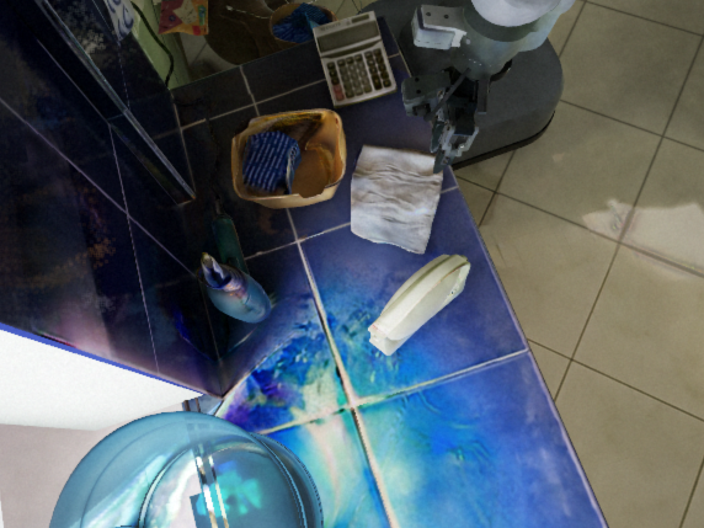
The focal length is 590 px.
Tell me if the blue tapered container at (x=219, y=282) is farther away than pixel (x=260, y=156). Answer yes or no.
No
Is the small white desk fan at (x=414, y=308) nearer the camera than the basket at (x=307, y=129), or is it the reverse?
The small white desk fan
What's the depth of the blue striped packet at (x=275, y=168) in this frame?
1012 millimetres
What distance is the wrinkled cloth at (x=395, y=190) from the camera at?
1058 millimetres
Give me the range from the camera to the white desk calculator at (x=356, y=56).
1140 millimetres
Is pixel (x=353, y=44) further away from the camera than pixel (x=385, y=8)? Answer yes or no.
No
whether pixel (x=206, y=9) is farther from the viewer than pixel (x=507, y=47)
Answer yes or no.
Yes
